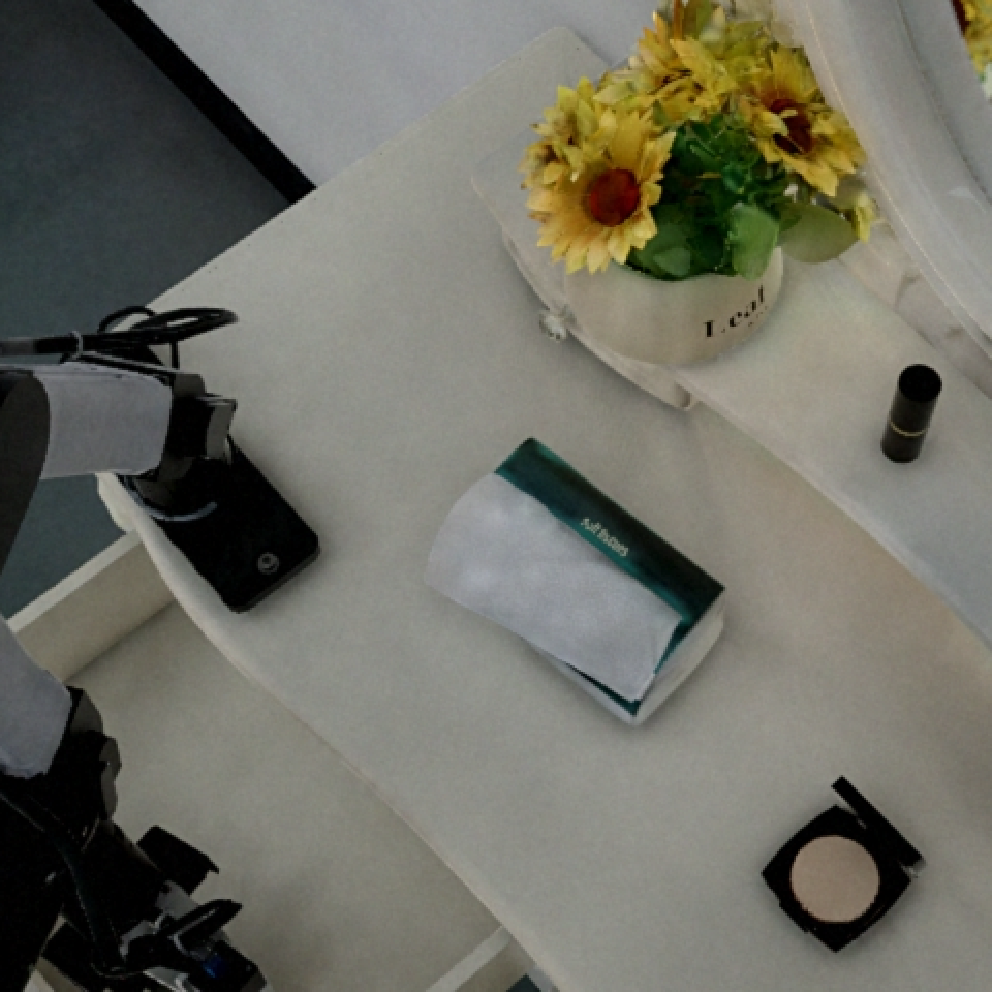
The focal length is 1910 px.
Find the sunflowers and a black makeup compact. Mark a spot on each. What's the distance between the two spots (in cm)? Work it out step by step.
Sunflowers: at (718, 135), depth ~ 100.8 cm
Black makeup compact: at (823, 862), depth ~ 109.2 cm
Offset in the image plane ~ 40.5 cm
Depth offset = 109.2 - 100.8 = 8.4 cm
Straight-line distance = sqrt(offset in the image plane**2 + depth offset**2) = sqrt(40.5**2 + 8.4**2) = 41.4 cm
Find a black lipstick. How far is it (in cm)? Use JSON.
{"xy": [920, 391], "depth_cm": 104.7}
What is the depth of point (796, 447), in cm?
111.6
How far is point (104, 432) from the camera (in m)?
0.988
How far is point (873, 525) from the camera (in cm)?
109.7
